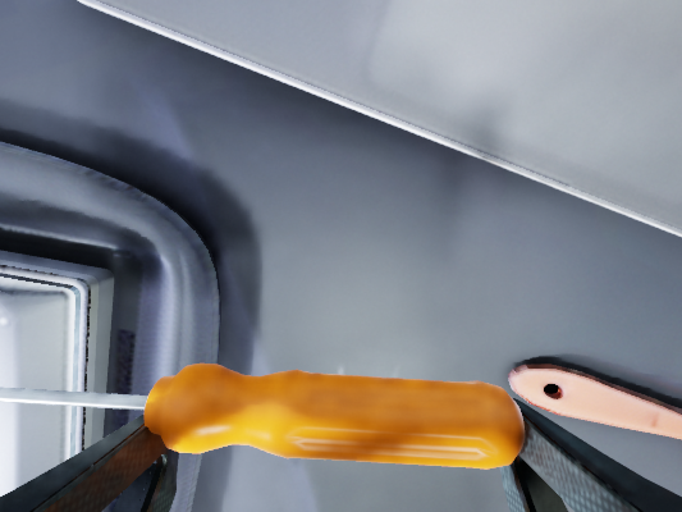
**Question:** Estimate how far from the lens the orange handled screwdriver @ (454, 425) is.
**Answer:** 0.076 meters

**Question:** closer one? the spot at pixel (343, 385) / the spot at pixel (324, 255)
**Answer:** The spot at pixel (343, 385)

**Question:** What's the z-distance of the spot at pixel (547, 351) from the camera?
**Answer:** 0.165 meters

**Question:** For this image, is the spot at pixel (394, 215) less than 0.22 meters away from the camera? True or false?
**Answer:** True

